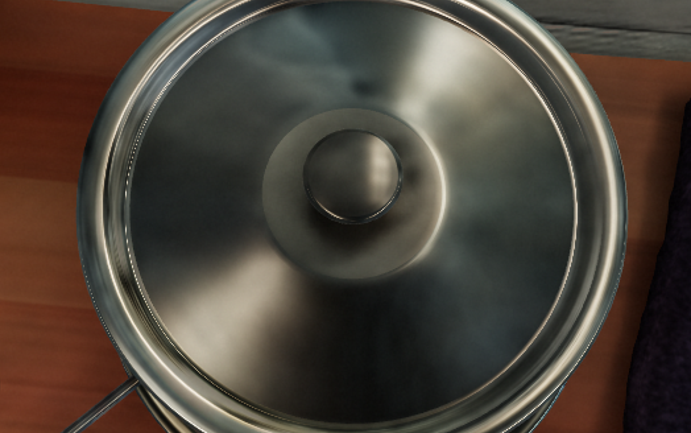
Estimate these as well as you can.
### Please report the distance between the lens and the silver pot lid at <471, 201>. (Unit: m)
0.176 metres

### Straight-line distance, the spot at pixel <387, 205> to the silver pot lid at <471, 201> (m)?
0.019 metres

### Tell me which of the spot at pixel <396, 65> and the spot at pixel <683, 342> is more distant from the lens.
the spot at pixel <683, 342>

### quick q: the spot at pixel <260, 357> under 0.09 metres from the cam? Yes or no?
no

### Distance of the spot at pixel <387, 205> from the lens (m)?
0.166 metres

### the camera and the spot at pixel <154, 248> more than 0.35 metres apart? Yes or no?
no

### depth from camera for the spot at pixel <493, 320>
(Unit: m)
0.172 metres

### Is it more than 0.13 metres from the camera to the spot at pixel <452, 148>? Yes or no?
yes

